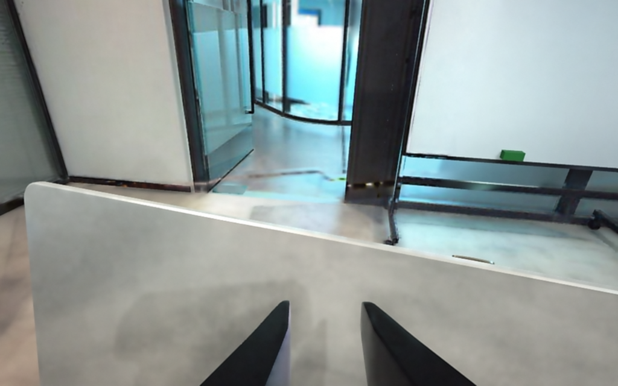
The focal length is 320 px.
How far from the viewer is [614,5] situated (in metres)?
1.319

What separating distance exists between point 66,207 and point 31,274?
0.050 metres

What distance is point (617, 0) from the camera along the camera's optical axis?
1.311 meters

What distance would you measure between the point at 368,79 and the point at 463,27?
52.7 centimetres

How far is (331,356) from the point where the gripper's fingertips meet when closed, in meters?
0.045

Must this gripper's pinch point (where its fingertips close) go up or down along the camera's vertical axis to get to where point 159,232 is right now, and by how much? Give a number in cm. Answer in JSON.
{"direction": "up", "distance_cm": 2.0}

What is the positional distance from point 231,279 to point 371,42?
1835mm

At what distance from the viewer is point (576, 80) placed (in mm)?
1451

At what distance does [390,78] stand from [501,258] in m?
1.135

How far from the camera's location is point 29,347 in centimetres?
110.8

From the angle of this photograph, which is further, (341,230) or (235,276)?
(341,230)

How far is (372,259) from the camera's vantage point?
118mm

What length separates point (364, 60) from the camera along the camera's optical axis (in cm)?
176.0

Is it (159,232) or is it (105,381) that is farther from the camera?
(105,381)

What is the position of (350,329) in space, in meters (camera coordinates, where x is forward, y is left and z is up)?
(0.125, -0.017, -0.054)

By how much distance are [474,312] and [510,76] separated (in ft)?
5.684

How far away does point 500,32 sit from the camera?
141.5 cm

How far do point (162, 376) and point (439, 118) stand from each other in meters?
1.686

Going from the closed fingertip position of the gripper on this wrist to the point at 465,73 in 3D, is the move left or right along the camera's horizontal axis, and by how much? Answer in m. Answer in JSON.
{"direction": "right", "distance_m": 0.737}

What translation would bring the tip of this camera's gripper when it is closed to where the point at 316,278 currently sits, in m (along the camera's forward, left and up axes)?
(0.031, 0.002, 0.004)

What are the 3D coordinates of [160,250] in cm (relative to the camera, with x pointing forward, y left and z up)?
(14.4, 6.8, -2.6)

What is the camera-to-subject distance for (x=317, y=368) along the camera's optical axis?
0.434ft

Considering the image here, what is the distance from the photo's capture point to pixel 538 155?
1.612 m

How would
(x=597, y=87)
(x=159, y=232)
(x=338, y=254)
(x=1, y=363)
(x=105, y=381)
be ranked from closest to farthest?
(x=338, y=254), (x=159, y=232), (x=105, y=381), (x=1, y=363), (x=597, y=87)

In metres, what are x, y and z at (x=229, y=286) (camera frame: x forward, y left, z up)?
(0.137, 0.035, -0.041)

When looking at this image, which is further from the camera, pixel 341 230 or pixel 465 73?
pixel 341 230

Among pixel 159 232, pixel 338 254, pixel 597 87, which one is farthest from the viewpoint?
pixel 597 87
